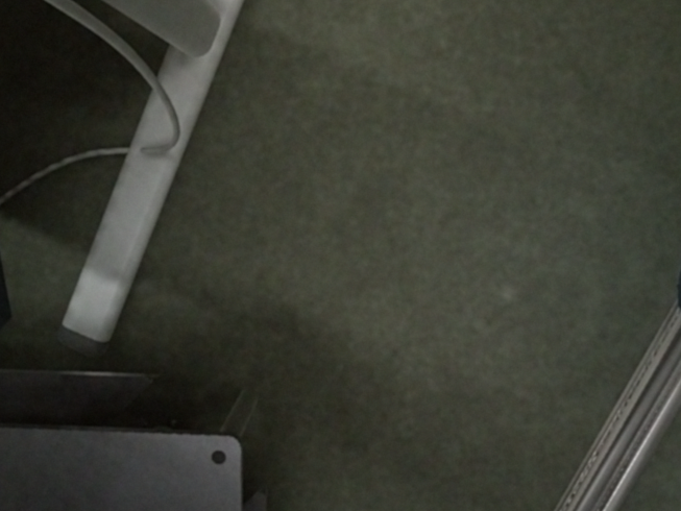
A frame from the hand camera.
> What's the distance from my viewpoint to the spot at <70, 1>? Answer in a sentence.
From the lens, the spot at <70, 1> is about 341 mm away.
> Which sits in front relative to the camera, the spot at <220, 445> or the spot at <161, 131>? Answer in a sentence.
Of the two, the spot at <220, 445> and the spot at <161, 131>, the one nearest the camera is the spot at <220, 445>.
> Tell me: the spot at <149, 202> or the spot at <173, 115>, which is nearer the camera? Answer in a sentence.
Comparing the spot at <149, 202> with the spot at <173, 115>, the nearer to the camera is the spot at <173, 115>.
> Along the viewing direction, how far away is the spot at <16, 475>? Answer in a sentence.
The estimated depth of the spot at <16, 475> from the camera is 589 mm.
